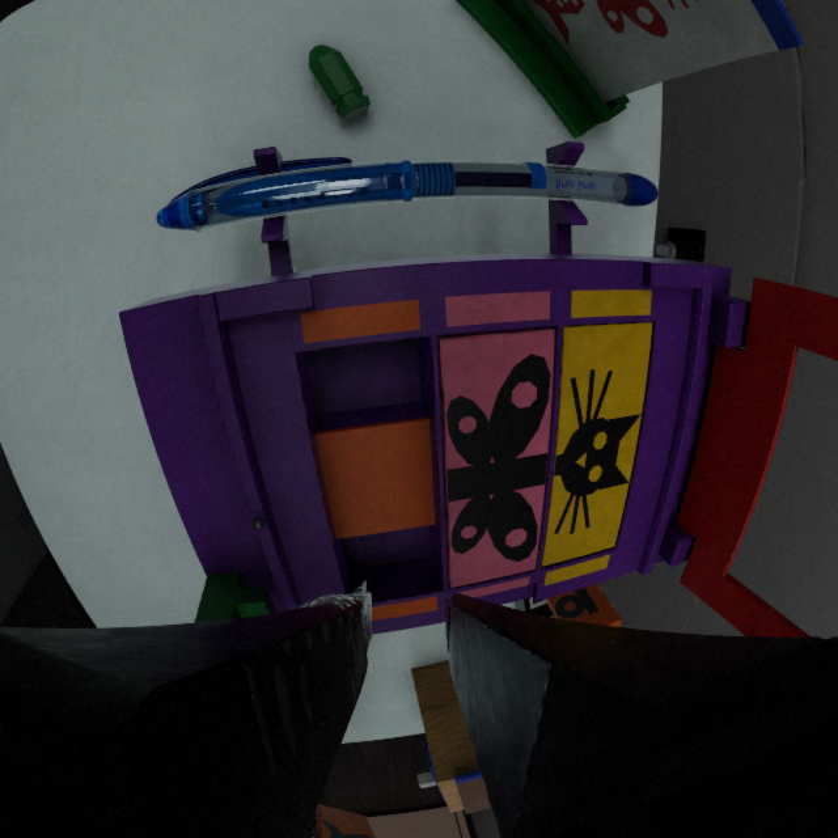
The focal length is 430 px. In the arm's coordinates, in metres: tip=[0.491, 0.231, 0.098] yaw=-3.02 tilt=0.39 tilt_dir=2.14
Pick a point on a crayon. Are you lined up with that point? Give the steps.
Crayon: pixel (342, 88)
Where the gripper would land: (385, 499)
Gap right in the image ~ -0.008 m
Gap up in the image ~ 0.156 m
Image right, in the arm's axes = (cos(yaw), sin(yaw)) = (cos(-3.02), sin(-3.02)) = (-0.993, -0.121)
Image up, in the arm's axes = (-sin(yaw), cos(yaw)) = (0.121, -0.993)
Move = gap right * image right + gap up * image up = -0.008 * (-0.993, -0.121) + 0.156 * (0.121, -0.993) = (0.027, -0.154) m
Goal = tip + move = (0.491, 0.231) + (0.027, -0.154) = (0.518, 0.077) m
Distance to move = sqrt(0.027**2 + (-0.154)**2) = 0.156 m
Lined up (within 0.02 m)? 0.156 >= 0.02, so no
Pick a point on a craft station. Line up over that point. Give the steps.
Craft station: pixel (309, 498)
Where the gripper would land: (385, 499)
Gap right in the image ~ -0.023 m
Gap up in the image ~ 0.007 m
Image right, in the arm's axes = (cos(yaw), sin(yaw)) = (cos(-3.02), sin(-3.02)) = (-0.993, -0.121)
Image up, in the arm's axes = (-sin(yaw), cos(yaw)) = (0.121, -0.993)
Move = gap right * image right + gap up * image up = -0.023 * (-0.993, -0.121) + 0.007 * (0.121, -0.993) = (0.024, -0.004) m
Goal = tip + move = (0.491, 0.231) + (0.024, -0.004) = (0.515, 0.227) m
Distance to move = sqrt(0.024**2 + (-0.004)**2) = 0.024 m
Already lined up (within 0.02 m)? 0.024 >= 0.02, so no
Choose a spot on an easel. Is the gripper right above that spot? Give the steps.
Easel: pixel (529, 36)
Where the gripper would land: (385, 499)
Gap right in the image ~ 0.090 m
Gap up in the image ~ 0.202 m
Image right, in the arm's axes = (cos(yaw), sin(yaw)) = (cos(-3.02), sin(-3.02)) = (-0.993, -0.121)
Image up, in the arm's axes = (-sin(yaw), cos(yaw)) = (0.121, -0.993)
Move = gap right * image right + gap up * image up = 0.090 * (-0.993, -0.121) + 0.202 * (0.121, -0.993) = (-0.065, -0.211) m
Goal = tip + move = (0.491, 0.231) + (-0.065, -0.211) = (0.426, 0.020) m
Distance to move = sqrt((-0.065)**2 + (-0.211)**2) = 0.221 m
Lined up (within 0.02 m)? 0.221 >= 0.02, so no
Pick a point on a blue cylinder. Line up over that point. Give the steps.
Blue cylinder: pixel (350, 186)
Where the gripper would land: (385, 499)
Gap right in the image ~ -0.007 m
Gap up in the image ~ 0.094 m
Image right, in the arm's axes = (cos(yaw), sin(yaw)) = (cos(-3.02), sin(-3.02)) = (-0.993, -0.121)
Image up, in the arm's axes = (-sin(yaw), cos(yaw)) = (0.121, -0.993)
Move = gap right * image right + gap up * image up = -0.007 * (-0.993, -0.121) + 0.094 * (0.121, -0.993) = (0.018, -0.092) m
Goal = tip + move = (0.491, 0.231) + (0.018, -0.092) = (0.509, 0.139) m
Distance to move = sqrt(0.018**2 + (-0.092)**2) = 0.094 m
Already lined up (within 0.02 m)? 0.094 >= 0.02, so no
